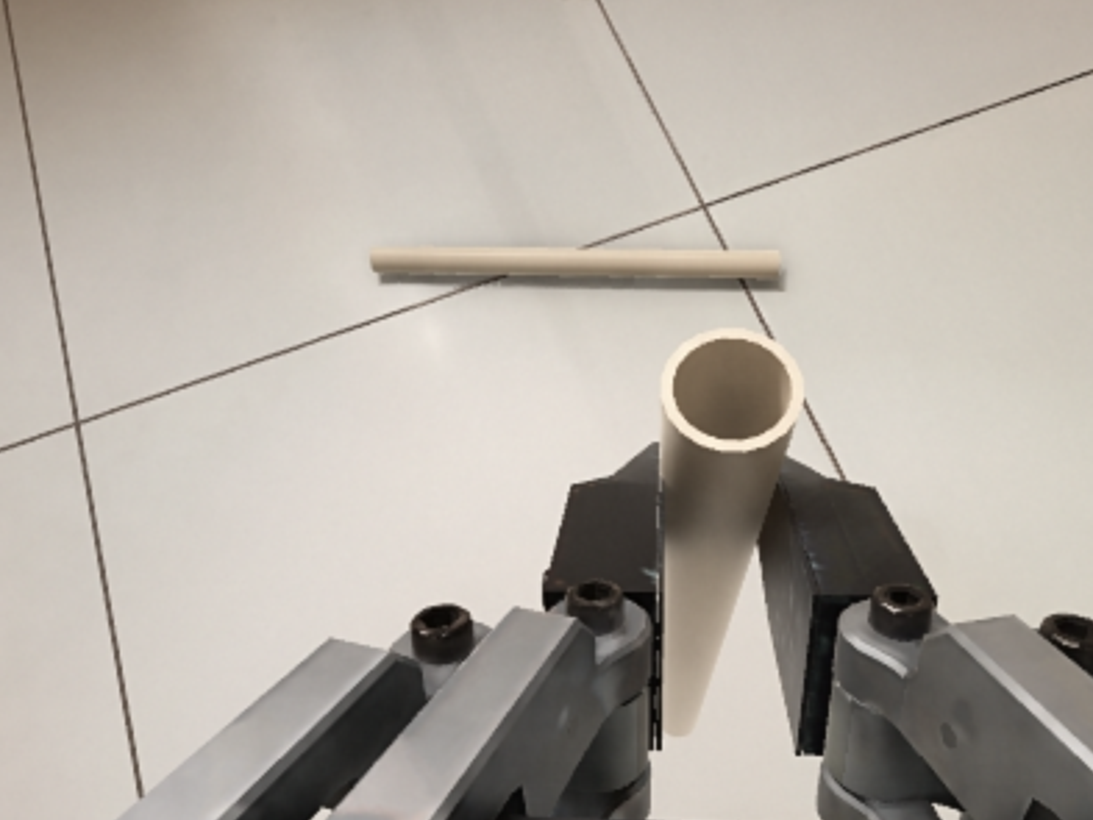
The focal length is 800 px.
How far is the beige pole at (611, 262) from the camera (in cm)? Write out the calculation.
Physical span ≈ 24.8 cm
Endpoints: (370, 259), (778, 265)
Span in pixels = √((778 - 370)² + (265 - 259)²) = 408 px
Depth = focal length × physical span / span in pixels = 800 × 24.8 / 408 = 48.6 cm
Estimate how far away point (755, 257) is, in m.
0.475
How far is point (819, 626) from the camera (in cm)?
7.9
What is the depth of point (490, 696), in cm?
5.1
